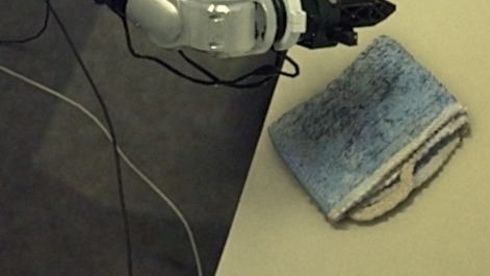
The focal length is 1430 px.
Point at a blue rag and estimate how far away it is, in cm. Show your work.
Location: (387, 142)
Endpoints: (304, 189), (437, 79)
Span in the image = sqrt((437 - 304)^2 + (189 - 79)^2) = 173 px
Physical span: about 17.1 cm
Distance = focal length * physical span / span in the image = 1430 * 17.1 / 173 = 141.3 cm
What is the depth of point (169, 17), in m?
1.25
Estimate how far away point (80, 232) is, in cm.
218.4
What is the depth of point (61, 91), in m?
2.29
